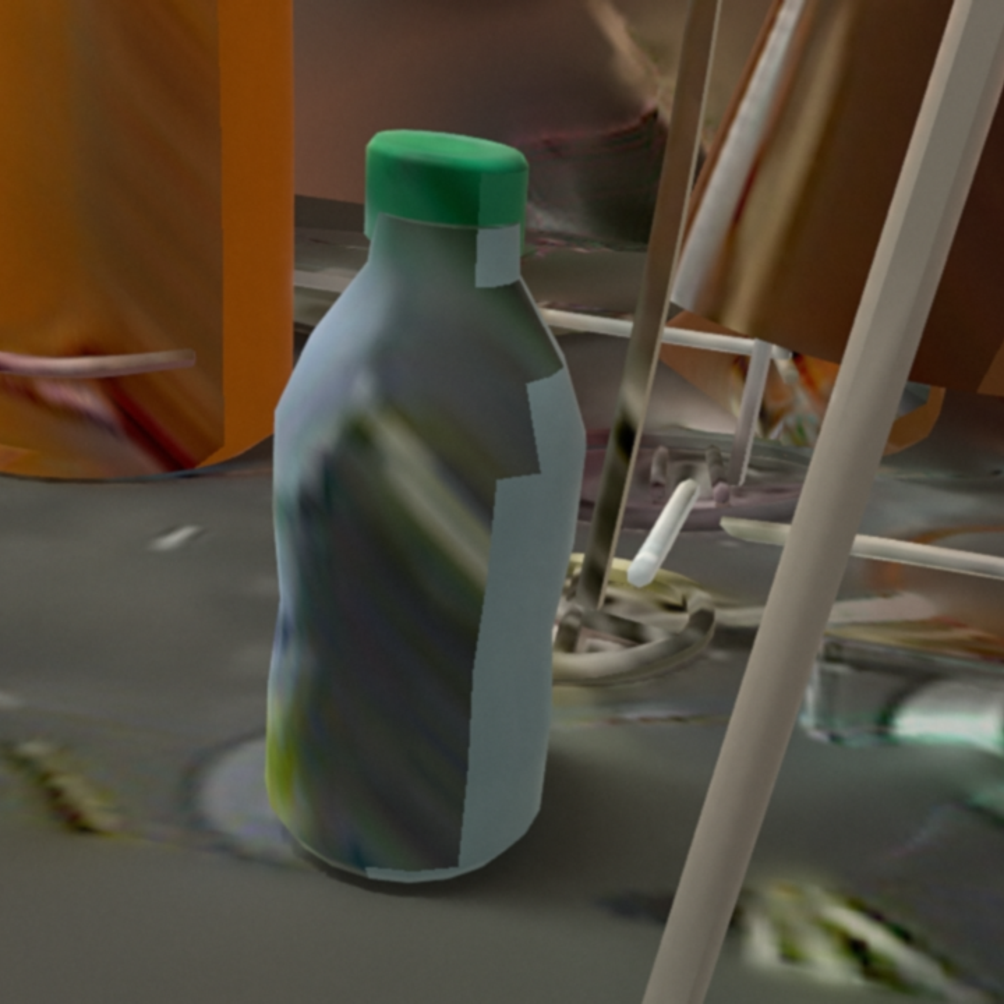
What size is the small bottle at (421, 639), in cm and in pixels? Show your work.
Physical size: about 12.7 cm
Opposite edges: (412, 882), (438, 223)
Apparent size = sqrt((438 - 412)^2 + (882 - 223)^2) = 660 px
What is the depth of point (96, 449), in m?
0.429
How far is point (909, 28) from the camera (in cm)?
30.0
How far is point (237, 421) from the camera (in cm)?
44.9
